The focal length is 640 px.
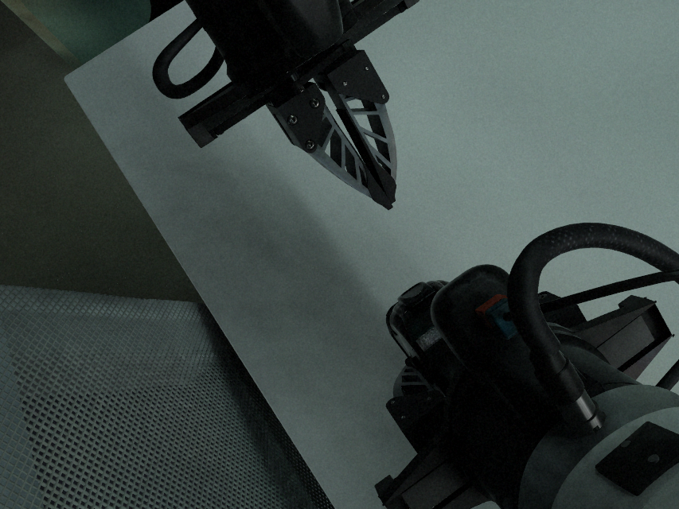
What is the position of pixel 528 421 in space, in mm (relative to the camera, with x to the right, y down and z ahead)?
(62, 55, 209)

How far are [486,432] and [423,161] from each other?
336mm

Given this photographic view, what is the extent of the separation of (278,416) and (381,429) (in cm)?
7.9

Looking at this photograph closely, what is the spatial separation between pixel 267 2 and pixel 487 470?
209 millimetres

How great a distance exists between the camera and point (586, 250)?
19.41 inches

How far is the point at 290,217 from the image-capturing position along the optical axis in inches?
21.42

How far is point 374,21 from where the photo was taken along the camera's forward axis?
14.19 inches

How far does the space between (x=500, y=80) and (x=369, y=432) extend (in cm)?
31.9

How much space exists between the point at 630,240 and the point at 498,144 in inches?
13.86

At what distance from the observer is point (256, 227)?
1.791 ft

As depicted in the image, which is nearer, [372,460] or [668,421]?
[668,421]

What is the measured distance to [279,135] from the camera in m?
0.575

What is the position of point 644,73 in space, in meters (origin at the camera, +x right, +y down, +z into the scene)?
(0.259, -0.154, 0.539)

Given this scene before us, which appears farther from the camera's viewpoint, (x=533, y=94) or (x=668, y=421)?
(x=533, y=94)

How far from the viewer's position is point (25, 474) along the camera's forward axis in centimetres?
33.4

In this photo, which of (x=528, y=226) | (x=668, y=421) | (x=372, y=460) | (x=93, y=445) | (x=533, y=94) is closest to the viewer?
(x=668, y=421)

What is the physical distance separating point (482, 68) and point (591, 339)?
0.355 meters

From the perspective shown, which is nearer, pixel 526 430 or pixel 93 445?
pixel 526 430

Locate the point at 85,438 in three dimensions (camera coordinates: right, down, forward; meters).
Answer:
(-0.145, 0.105, 0.372)

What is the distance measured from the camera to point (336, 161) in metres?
0.379

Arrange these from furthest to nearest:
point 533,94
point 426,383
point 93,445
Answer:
point 533,94 → point 93,445 → point 426,383

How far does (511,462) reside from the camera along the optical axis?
8.63 inches

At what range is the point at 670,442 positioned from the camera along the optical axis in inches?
6.28
